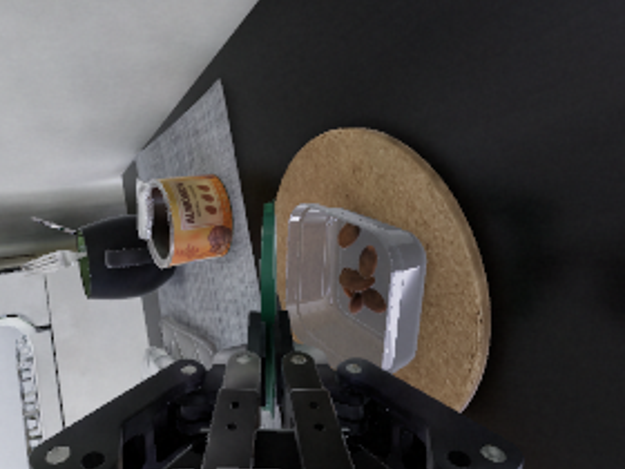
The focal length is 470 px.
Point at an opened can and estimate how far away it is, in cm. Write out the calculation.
Pixel: (186, 206)
Opposite edges: (183, 176), (188, 263)
Span in the image = √((188 − 183)² + (263 − 176)²) = 87 px
True span ≈ 8.0 cm
Distance = focal length × true span ÷ span in the image = 470 × 8.0 ÷ 87 = 43.2 cm
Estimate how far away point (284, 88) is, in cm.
34.4
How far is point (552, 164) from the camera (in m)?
0.184
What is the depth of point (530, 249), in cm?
19.6
